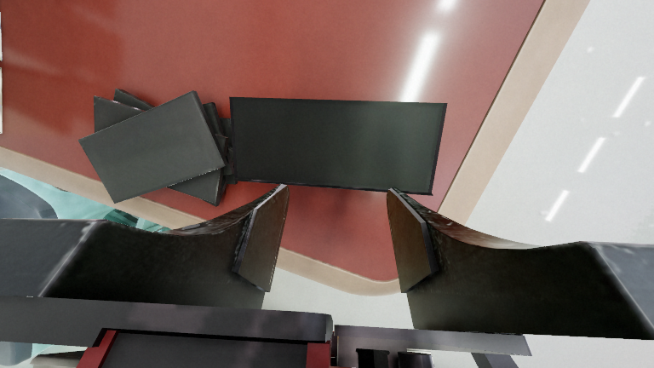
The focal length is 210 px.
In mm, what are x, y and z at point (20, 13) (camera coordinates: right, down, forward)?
(-406, -226, 275)

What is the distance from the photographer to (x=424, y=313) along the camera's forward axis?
0.092m

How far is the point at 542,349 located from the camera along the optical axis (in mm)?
1174

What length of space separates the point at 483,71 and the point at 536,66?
0.050m

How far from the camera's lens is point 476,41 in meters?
0.221

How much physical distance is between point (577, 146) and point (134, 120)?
148.7 cm

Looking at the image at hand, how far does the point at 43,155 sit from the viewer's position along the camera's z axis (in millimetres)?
326

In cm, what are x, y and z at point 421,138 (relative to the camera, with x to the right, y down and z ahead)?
(7.5, -3.6, 16.6)

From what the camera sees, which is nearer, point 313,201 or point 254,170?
point 254,170

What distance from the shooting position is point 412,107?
162 mm

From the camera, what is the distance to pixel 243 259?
3.31 inches

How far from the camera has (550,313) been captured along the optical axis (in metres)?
0.037

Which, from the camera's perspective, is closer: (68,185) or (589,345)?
(68,185)

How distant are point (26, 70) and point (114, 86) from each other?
0.138 m

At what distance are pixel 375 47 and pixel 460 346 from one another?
0.266 meters

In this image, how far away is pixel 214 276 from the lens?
6.9 cm

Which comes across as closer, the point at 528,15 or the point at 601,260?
the point at 601,260
